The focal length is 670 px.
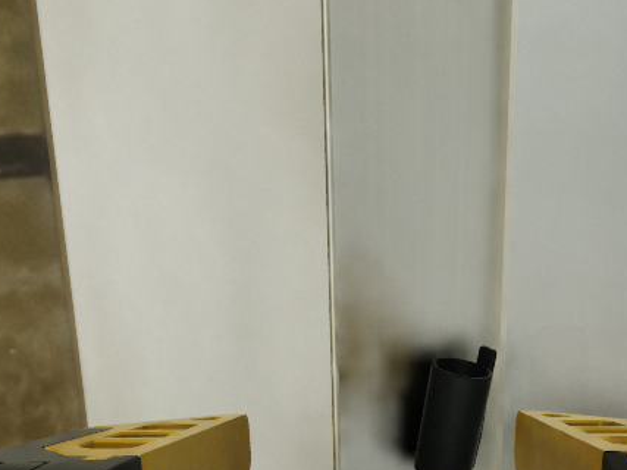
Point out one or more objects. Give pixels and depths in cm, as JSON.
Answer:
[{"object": "black cap", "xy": [467, 397], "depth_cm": 16.6}]

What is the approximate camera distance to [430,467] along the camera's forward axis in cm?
17.0

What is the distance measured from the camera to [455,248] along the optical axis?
17.5 cm

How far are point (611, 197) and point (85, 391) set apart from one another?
87.2 centimetres

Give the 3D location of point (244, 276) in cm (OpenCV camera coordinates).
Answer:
(-3.7, 2.4, 38.1)

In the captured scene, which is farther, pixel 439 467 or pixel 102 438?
pixel 439 467

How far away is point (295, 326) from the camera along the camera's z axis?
331 millimetres

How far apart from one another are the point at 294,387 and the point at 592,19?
0.799 ft

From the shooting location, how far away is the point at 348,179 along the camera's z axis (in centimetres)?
15.7

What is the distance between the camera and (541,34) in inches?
6.31

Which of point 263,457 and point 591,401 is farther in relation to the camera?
point 263,457

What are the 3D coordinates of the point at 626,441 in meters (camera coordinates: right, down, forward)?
(0.055, 0.036, 0.111)

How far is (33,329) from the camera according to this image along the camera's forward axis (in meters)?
0.930

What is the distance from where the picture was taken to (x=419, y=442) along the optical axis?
175 mm

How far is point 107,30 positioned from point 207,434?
496 millimetres

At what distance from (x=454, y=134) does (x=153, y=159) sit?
14.49 inches

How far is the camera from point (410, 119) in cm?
16.2

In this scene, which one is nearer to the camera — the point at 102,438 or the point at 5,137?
the point at 102,438
